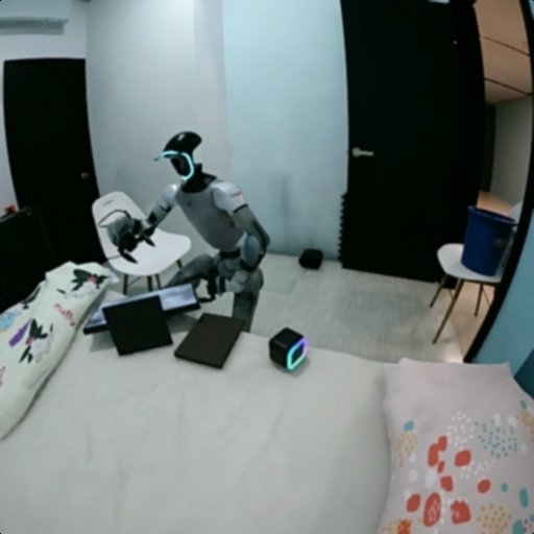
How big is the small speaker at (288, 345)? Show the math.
True span ≈ 10.2 cm
Edge pixels: (273, 361), (301, 333)
Span in the image = √((301 − 273)² + (361 − 333)²) = 40 px
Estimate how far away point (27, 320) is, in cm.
68.0
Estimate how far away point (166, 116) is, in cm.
156.8
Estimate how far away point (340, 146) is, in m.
1.690
